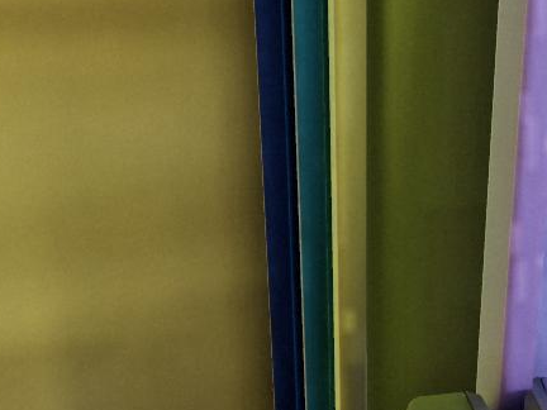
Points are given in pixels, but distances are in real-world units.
Q: distance between pixel (93, 316) and pixel (315, 179)?
3.6 centimeters
Can you tell how far pixel (250, 324) is from the camera?
11.9 centimeters
Which object lies further away from the lens, pixel (71, 347) or pixel (315, 179)?
pixel (71, 347)
From where this photo was taken, how far away is pixel (337, 6)?
7.4 centimeters
depth from camera for pixel (93, 316)
11.3 centimeters
Camera distance of pixel (209, 301)?
11.6 centimeters
How far away from the viewer does pixel (62, 86) sit?
10.3 centimeters
